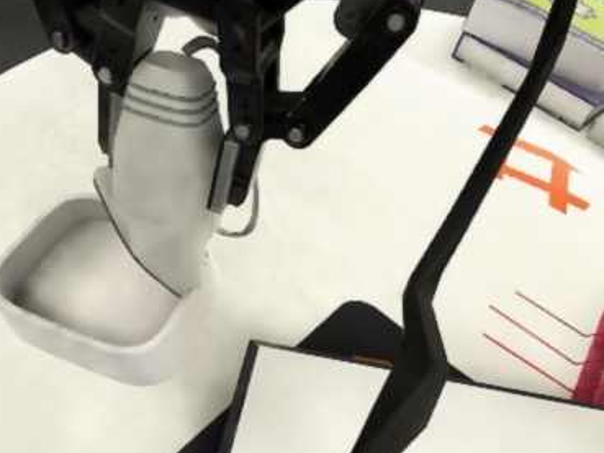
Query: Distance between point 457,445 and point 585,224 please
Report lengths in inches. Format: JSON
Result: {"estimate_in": 13.4}
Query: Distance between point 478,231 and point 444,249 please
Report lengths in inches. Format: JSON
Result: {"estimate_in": 16.1}
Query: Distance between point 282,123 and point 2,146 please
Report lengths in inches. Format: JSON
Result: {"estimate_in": 12.8}
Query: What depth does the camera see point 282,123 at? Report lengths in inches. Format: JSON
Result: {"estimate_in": 7.5}
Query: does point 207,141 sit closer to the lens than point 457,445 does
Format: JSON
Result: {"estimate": true}
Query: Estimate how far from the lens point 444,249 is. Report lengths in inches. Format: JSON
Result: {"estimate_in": 4.3}
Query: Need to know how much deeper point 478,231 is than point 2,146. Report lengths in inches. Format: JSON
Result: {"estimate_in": 3.0}
